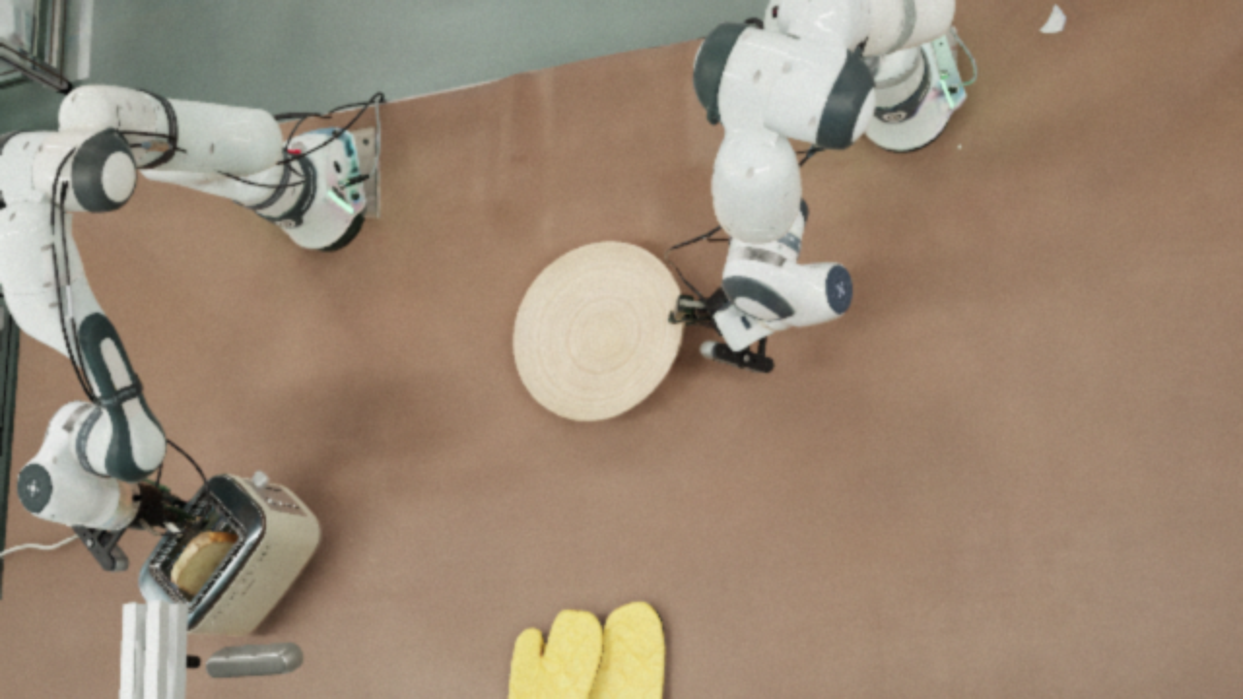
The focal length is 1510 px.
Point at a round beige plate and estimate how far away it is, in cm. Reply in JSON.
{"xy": [583, 346], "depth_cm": 245.5}
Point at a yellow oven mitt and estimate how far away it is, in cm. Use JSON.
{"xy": [628, 672], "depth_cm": 230.3}
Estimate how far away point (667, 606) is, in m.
2.32
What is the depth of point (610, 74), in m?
2.57
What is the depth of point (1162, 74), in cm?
222.9
